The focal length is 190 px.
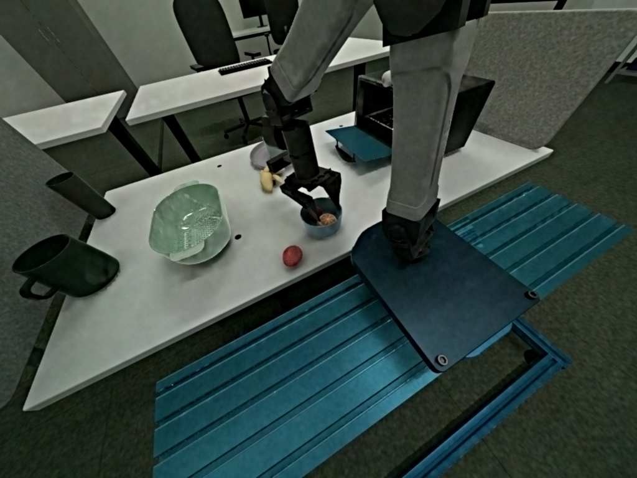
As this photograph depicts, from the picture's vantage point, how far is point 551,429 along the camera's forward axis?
65.8 cm

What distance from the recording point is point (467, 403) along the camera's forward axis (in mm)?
719

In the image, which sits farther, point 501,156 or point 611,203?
point 611,203

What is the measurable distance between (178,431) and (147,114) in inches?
48.09

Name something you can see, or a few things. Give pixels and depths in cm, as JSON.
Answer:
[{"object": "keyboard", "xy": [238, 68], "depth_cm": 129.1}, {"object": "green colander", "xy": [175, 206], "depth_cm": 59.1}]

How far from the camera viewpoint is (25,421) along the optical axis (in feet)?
2.717

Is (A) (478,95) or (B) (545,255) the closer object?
(B) (545,255)

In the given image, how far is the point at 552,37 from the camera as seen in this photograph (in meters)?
0.539

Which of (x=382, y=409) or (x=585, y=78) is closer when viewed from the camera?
(x=382, y=409)

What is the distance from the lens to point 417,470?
0.565m

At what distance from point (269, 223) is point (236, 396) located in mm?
408

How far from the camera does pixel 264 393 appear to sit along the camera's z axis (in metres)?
0.344

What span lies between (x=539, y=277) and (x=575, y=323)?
82.6cm

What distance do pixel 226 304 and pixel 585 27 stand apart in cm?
112.2

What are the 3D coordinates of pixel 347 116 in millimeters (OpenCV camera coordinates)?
(153, -650, 1025)

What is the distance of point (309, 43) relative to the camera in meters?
0.236

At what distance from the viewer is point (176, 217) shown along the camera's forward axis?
1.948 ft

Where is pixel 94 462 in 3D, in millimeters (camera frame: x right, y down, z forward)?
(-842, 839, 727)
